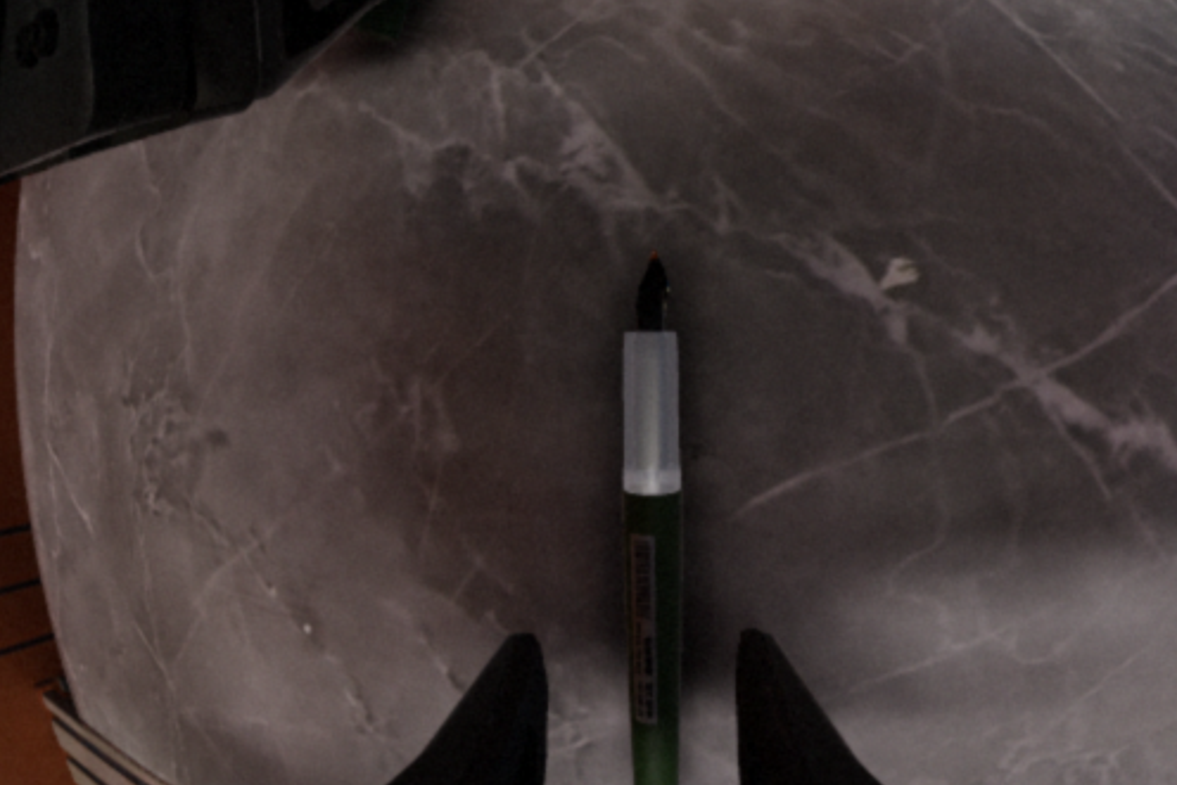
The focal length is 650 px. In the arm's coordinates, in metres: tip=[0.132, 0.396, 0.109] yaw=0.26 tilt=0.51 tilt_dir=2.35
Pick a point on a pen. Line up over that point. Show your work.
Pen: at (656, 643)
Spot straight below the gripper: (677, 606)
Gap right in the picture ≈ -0.004 m
Gap up in the picture ≈ -0.007 m
Picture right, in the arm's axes = (cos(yaw), sin(yaw)) = (cos(0.26), sin(0.26)) = (0.966, 0.257)
Picture up, in the arm's axes = (-sin(yaw), cos(yaw)) = (-0.257, 0.966)
Move = gap right * picture right + gap up * picture up = -0.004 * (0.966, 0.257) + (-0.007) * (-0.257, 0.966) = (-0.002, -0.008) m
Target = tip + move = (0.132, 0.396) + (-0.002, -0.008) = (0.130, 0.388) m
Length of the move = sqrt((-0.002)^2 + (-0.008)^2) = 0.008 m
Lined up before moving (within 0.02 m)? 0.008 < 0.02, so yes
